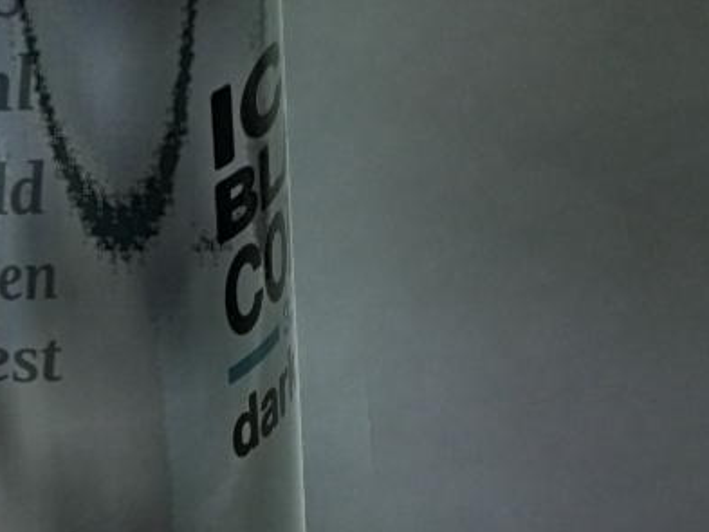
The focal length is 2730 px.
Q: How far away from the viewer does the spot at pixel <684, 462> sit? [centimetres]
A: 41.9cm
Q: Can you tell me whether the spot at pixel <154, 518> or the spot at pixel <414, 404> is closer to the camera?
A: The spot at pixel <154, 518>
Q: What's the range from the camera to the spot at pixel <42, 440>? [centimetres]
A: 31.1cm
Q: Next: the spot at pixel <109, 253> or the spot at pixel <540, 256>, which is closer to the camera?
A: The spot at pixel <109, 253>
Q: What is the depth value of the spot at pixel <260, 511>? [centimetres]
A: 33.2cm
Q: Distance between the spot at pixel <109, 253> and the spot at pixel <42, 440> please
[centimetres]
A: 2.6cm
